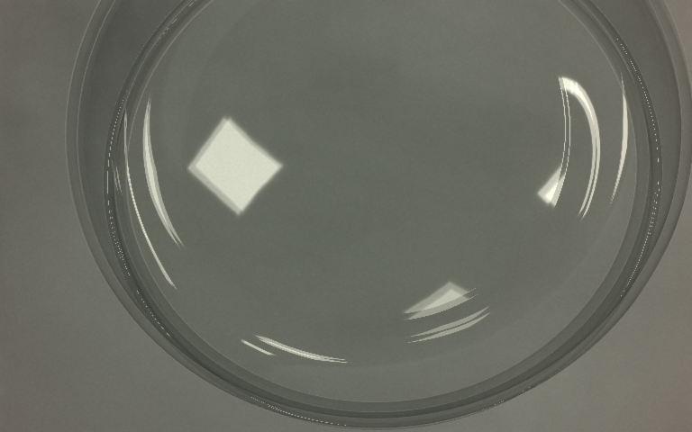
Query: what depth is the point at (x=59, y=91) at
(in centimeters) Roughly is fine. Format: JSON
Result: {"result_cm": 11}
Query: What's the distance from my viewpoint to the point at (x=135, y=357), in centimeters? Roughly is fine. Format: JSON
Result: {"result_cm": 13}
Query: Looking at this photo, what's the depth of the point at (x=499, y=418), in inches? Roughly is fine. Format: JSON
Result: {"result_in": 6}
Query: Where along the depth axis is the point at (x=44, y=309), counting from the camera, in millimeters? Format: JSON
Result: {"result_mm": 130}
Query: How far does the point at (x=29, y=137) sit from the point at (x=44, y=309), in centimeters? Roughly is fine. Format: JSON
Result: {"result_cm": 3}
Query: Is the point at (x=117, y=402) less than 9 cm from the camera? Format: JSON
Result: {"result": false}
